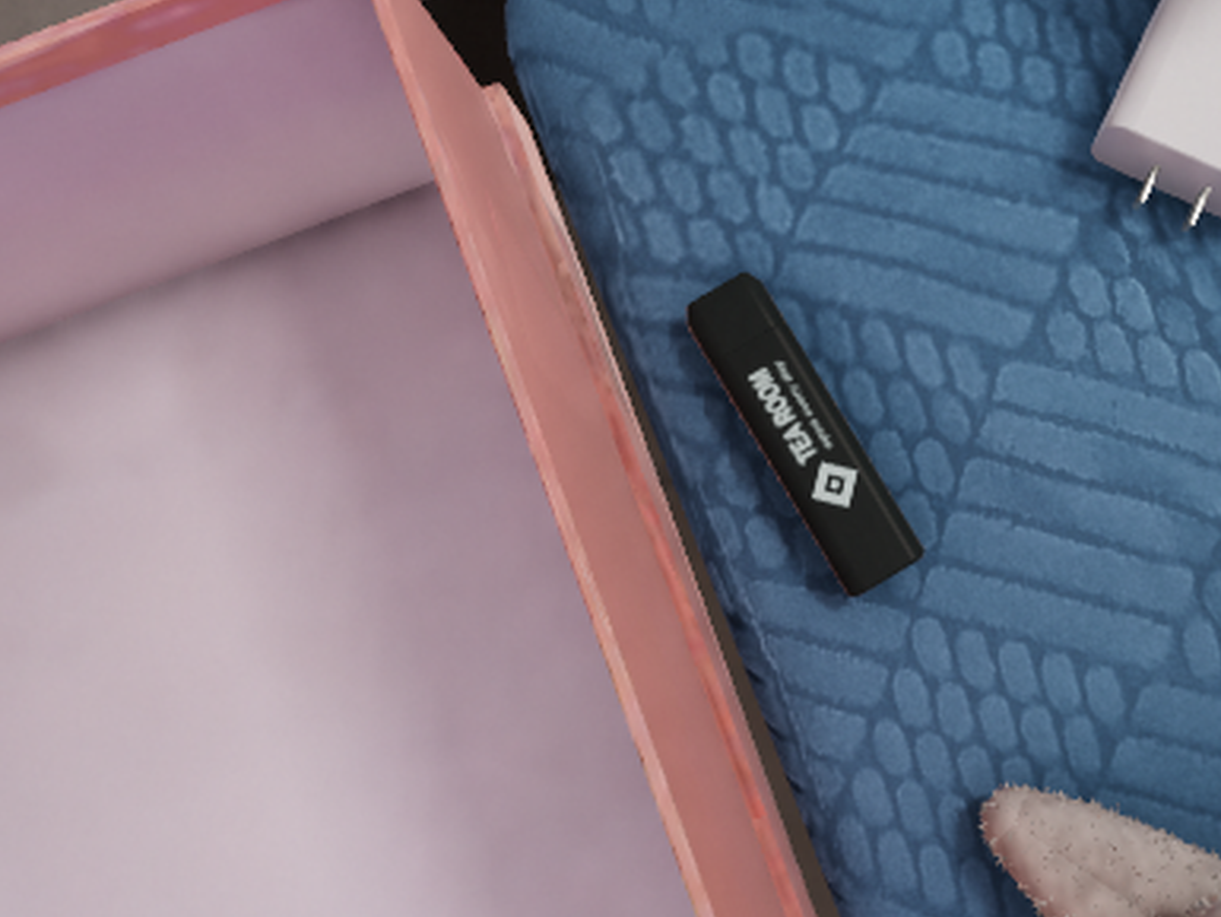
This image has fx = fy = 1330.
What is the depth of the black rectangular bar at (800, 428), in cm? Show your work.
Physical size ≈ 7.9 cm
Edges: (716, 288), (889, 577)
Size in the image = √((889 − 716)² + (577 − 288)²) = 337 px
Depth = focal length × physical size / size in the image = 1330 × 7.9 / 337 = 31.2 cm
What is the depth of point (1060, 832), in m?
0.29
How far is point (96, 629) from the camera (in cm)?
31.8
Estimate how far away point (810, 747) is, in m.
0.32
